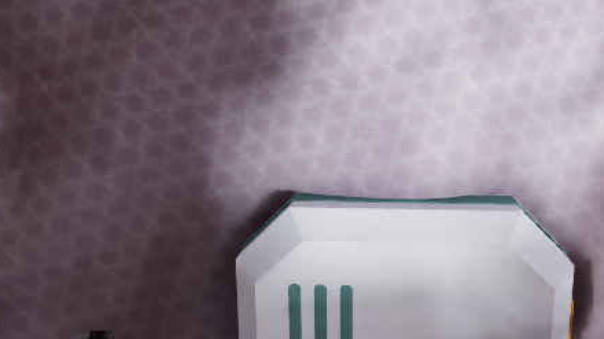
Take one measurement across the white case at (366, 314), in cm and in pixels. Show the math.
Actual size ≈ 5.9 cm
Opposite edges: (238, 313), (572, 316)
Size in pixels = √((572 - 238)² + (316 - 313)²) = 334 px
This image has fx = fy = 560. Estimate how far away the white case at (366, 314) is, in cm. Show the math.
Depth = focal length × actual size / size in pixels = 560 × 5.9 / 334 = 9.9 cm
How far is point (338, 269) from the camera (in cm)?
9.6
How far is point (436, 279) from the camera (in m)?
0.096
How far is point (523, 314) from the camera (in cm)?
9.7
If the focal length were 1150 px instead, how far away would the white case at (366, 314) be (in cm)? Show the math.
Depth = focal length × actual size / size in pixels = 1150 × 5.9 / 334 = 20.3 cm
